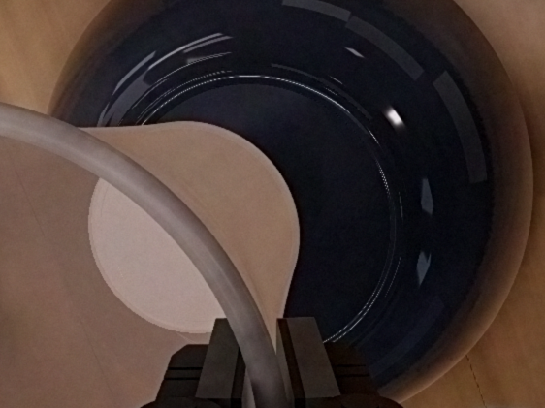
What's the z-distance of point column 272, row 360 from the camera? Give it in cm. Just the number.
12.3
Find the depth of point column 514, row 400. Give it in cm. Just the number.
34.1
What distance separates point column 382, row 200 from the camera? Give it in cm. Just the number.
27.6
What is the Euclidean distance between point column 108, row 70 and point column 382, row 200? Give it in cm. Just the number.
10.5
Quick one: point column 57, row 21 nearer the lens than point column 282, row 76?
no
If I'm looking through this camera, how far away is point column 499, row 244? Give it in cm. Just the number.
29.5
